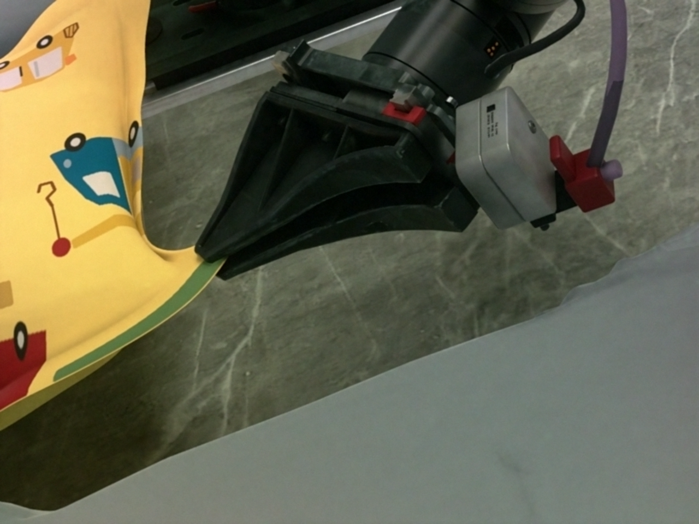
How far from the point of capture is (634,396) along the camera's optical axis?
59.2cm

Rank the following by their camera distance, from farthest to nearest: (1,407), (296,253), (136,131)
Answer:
(296,253) > (136,131) > (1,407)

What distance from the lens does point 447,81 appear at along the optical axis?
2.340 feet

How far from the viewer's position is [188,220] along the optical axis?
96.3 centimetres

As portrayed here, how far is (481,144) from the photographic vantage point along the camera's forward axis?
2.098 feet

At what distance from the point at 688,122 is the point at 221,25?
1.034 ft

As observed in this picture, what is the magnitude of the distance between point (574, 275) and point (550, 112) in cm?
13.0

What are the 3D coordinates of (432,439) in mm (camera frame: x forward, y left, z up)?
(600, -30, -65)

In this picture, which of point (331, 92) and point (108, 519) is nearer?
point (108, 519)

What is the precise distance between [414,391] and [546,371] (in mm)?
52

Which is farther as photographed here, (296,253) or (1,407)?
(296,253)

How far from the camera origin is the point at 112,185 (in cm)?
81.0

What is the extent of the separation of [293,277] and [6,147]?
6.70 inches

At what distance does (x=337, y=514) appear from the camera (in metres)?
0.585

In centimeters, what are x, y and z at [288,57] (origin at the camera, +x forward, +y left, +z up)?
(73.3, 2.7, 9.1)

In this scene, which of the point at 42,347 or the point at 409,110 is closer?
the point at 409,110

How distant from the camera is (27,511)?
0.667 meters

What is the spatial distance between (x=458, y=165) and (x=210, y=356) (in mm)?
282

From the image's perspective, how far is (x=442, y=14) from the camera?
0.719 meters

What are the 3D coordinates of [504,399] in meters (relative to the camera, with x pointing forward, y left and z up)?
(0.607, -0.057, -0.051)

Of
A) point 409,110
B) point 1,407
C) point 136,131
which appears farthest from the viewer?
point 136,131

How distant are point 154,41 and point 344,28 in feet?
0.404

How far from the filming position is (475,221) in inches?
35.21
